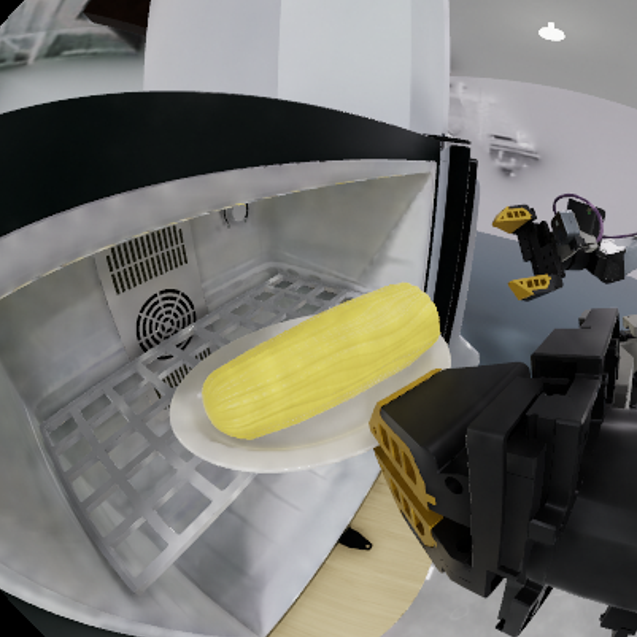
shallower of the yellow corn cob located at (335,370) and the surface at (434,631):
yellow corn cob located at (335,370)
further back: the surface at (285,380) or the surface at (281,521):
surface at (281,521)
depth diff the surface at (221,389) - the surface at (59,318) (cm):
-6.8
